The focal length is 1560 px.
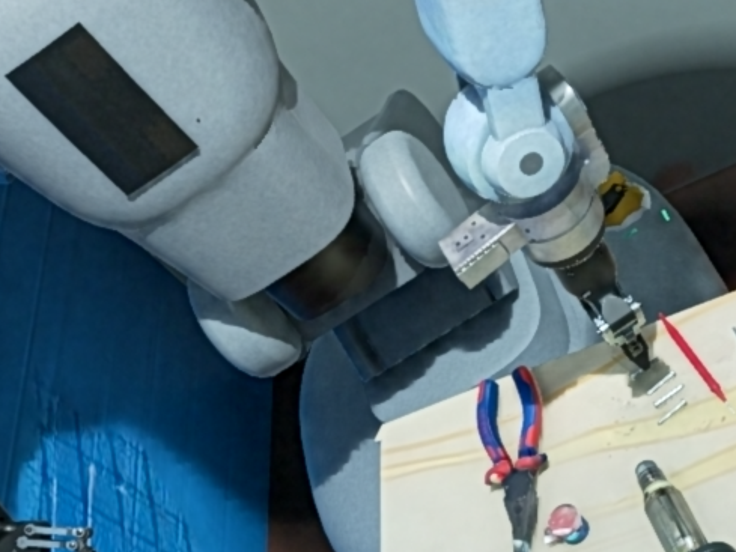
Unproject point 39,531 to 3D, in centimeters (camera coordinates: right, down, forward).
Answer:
(-29.9, 23.5, 145.8)

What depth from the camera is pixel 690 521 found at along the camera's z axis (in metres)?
1.219

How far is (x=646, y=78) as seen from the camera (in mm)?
2028

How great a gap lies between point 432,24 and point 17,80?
1.214ft

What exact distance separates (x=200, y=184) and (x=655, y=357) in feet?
1.399

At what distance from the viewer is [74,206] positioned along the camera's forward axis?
137.5cm

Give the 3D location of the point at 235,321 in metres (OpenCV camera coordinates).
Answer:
(-0.129, 0.045, 1.553)

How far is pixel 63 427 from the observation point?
6.421 feet

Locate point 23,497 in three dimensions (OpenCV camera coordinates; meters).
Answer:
(-0.396, 0.256, 1.842)

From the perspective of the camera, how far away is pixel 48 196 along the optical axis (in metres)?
1.379

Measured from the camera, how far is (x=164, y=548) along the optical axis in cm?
204.6

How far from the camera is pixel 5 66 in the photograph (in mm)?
1272

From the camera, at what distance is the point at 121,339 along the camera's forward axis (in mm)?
2138

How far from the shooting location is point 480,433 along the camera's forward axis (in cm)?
142.1
